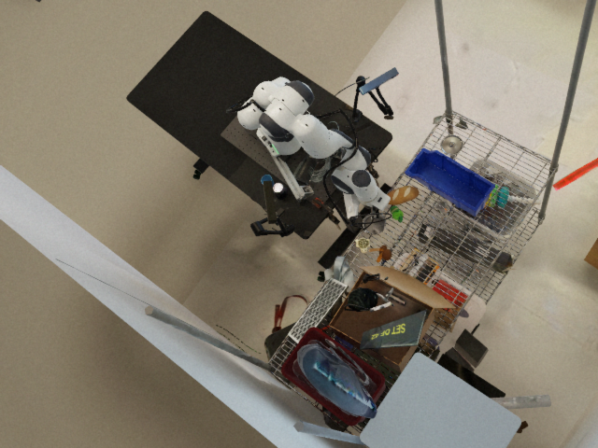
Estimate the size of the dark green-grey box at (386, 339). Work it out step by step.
Actual size ≈ 24.3 cm
Endpoints: (359, 349), (423, 326)
Apparent size = √((423 - 359)² + (349 - 326)²) = 68 px
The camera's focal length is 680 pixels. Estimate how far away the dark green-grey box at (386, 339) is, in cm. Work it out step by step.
Distance from the camera = focal length × actual size / apparent size = 680 × 24.3 / 68 = 243.0 cm
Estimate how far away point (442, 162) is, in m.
2.83
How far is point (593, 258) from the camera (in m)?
3.21
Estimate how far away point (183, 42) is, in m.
3.38
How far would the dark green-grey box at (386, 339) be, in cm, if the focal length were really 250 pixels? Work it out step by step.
Distance from the camera = focal length × actual size / apparent size = 250 × 24.3 / 68 = 89.3 cm
